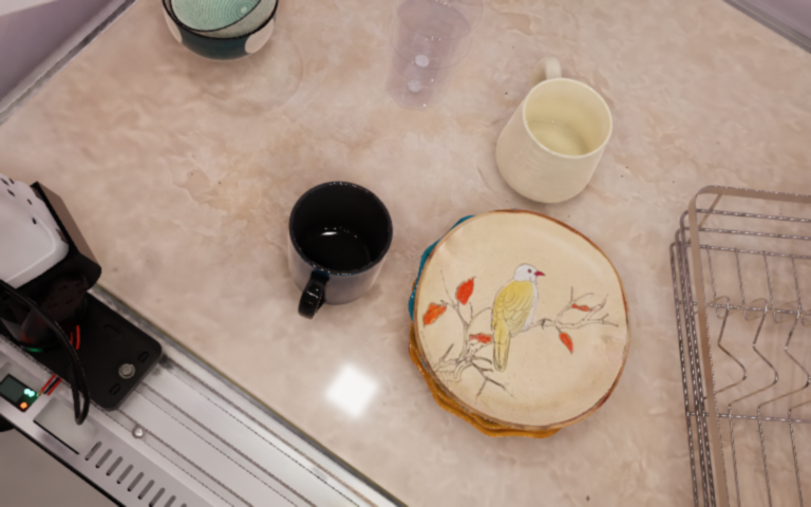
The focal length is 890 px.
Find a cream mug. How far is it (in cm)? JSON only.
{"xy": [569, 118], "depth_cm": 92.6}
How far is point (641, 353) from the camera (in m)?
0.857
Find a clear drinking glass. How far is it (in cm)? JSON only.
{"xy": [427, 91], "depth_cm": 88.6}
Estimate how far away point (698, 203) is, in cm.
93.7
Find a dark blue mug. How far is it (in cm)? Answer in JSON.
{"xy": [345, 223], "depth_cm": 84.4}
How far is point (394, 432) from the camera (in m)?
0.790
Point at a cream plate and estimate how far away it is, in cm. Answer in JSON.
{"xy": [504, 304], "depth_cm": 79.5}
